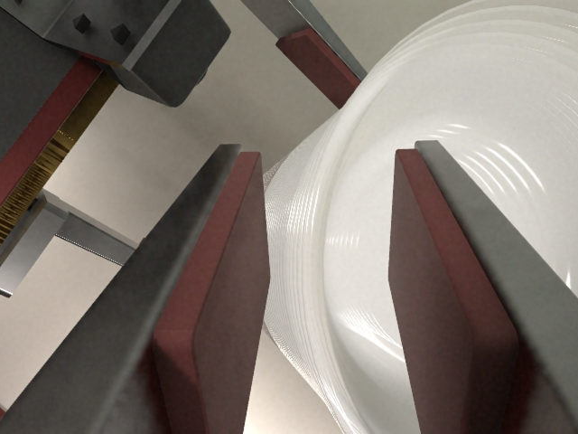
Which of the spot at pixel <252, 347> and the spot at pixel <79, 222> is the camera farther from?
The spot at pixel <79, 222>.
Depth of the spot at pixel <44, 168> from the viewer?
134 millimetres.
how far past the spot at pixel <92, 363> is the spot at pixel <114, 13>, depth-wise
71 millimetres.
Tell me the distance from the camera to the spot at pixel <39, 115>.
115 millimetres.
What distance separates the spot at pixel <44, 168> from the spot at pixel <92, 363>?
119 millimetres.
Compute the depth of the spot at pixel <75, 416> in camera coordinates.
27 millimetres.
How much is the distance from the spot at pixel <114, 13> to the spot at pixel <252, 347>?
80 millimetres.
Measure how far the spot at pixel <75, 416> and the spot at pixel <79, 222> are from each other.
115 millimetres.
